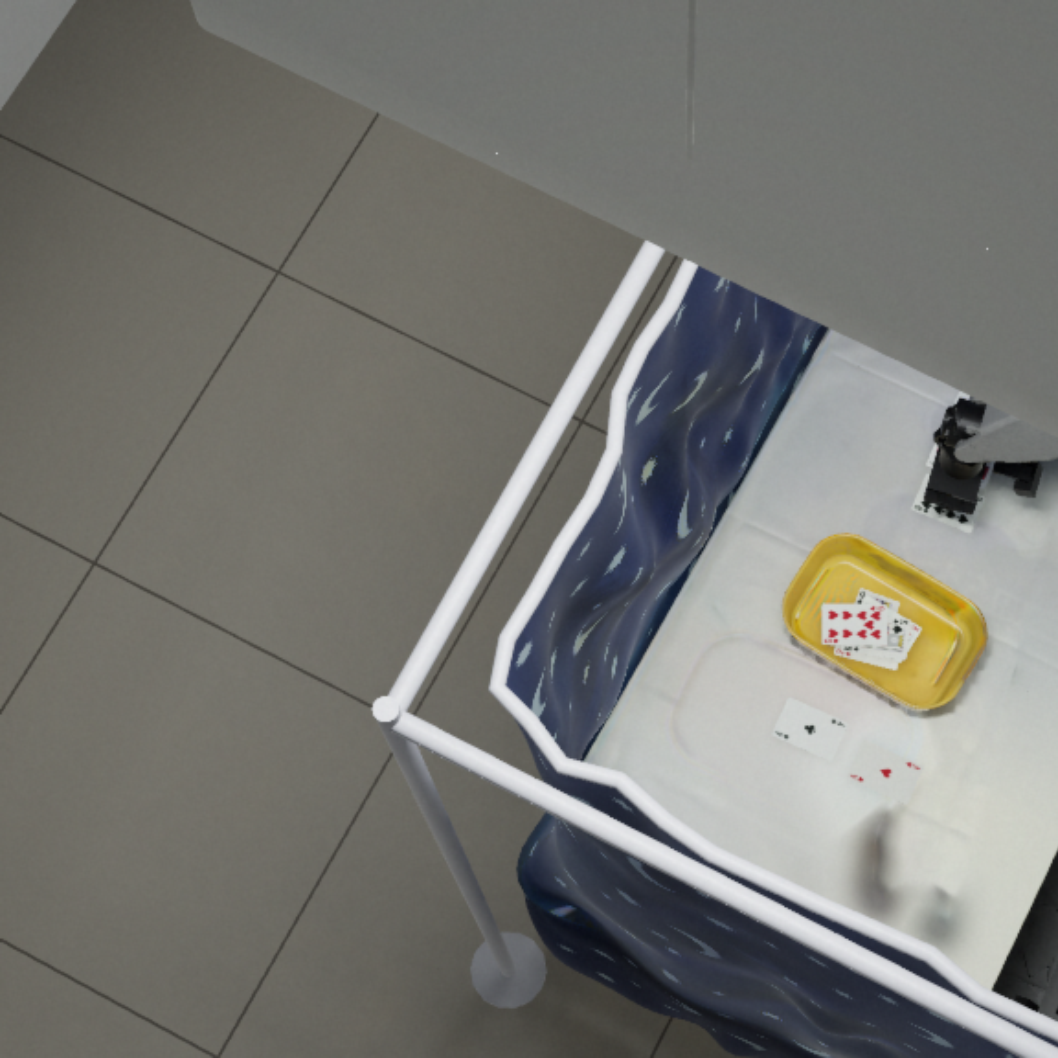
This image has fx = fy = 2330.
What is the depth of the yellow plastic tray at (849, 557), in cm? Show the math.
Real span ≈ 25.9 cm
Edge pixels: (799, 570), (969, 672)
Span in pixels = √((969 - 799)² + (672 - 570)²) = 198 px
Depth = focal length × real span / span in pixels = 2330 × 25.9 / 198 = 304.8 cm
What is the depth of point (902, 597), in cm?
311.1
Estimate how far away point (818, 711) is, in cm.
306.2
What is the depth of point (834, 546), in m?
3.10
